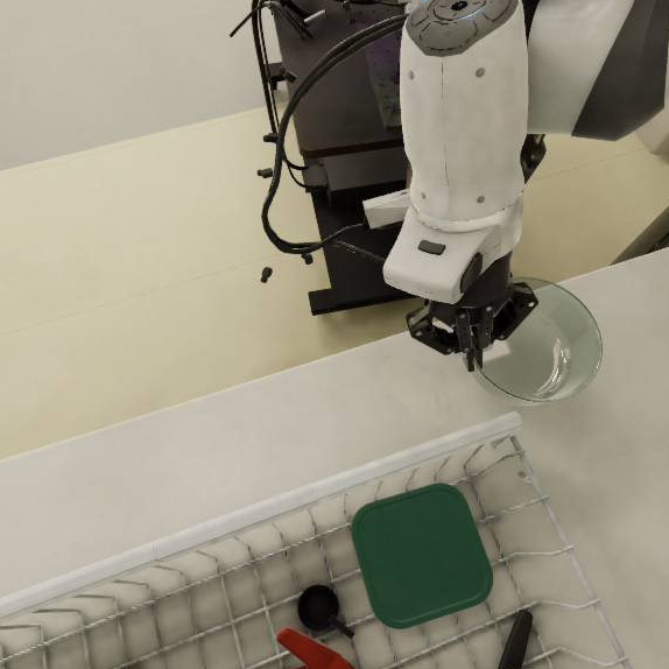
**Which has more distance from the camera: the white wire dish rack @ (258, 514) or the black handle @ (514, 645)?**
The black handle is further away.

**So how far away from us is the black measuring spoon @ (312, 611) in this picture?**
It's roughly 0.517 m from the lens.

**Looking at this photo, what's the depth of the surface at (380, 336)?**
I'd estimate 1.565 m.

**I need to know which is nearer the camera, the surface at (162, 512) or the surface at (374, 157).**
Looks like the surface at (162, 512).

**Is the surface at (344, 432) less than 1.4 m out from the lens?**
yes

